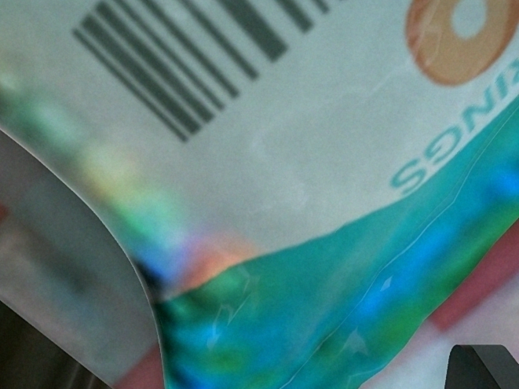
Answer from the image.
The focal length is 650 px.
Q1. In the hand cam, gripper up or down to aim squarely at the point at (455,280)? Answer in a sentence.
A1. In the wrist camera image, pointing straight at the point at (455,280) requires the gripper to move up.

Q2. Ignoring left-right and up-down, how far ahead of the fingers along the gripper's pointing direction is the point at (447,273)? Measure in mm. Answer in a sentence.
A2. Depth-wise, along the approach, the point at (447,273) lies in front of the fingers by 6 mm.

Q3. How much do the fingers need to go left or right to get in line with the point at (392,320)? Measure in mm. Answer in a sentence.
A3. Relative to the jaws, the side-to-side position of the point at (392,320) is 36 mm right.

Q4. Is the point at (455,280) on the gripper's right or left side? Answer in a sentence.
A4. Relative to the end effector, the point at (455,280) falls on the right.

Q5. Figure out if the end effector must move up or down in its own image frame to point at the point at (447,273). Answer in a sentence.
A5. To line up on the point at (447,273), the camera view shows the gripper should go up.

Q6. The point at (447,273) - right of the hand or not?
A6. yes

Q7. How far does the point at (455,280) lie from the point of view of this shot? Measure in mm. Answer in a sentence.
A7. The point at (455,280) appears at a camera distance of 112 mm.

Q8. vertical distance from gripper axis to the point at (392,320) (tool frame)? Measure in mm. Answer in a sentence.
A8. To line the gripper up with the point at (392,320) in its own frame, it must move 7 mm up.

